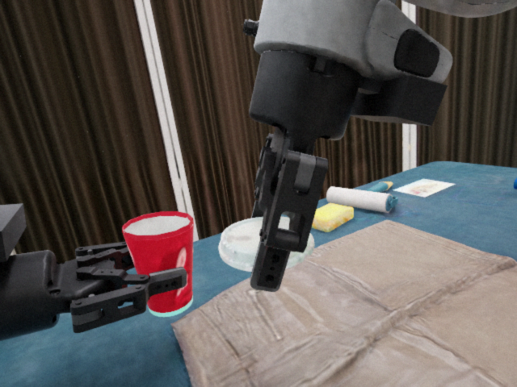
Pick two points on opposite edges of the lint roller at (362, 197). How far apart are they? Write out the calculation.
Actual span ≈ 17.2 cm
Opposite edges: (326, 197), (397, 197)
Span in pixels = 397 − 326 = 71 px
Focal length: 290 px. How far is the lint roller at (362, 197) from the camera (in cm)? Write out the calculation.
Depth = focal length × actual span / span in pixels = 290 × 17.2 / 71 = 70.3 cm
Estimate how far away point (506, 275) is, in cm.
41.1
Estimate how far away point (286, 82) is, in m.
0.18
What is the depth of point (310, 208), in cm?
16.7
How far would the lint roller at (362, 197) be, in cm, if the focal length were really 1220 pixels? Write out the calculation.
Depth = focal length × actual span / span in pixels = 1220 × 17.2 / 71 = 295.5 cm
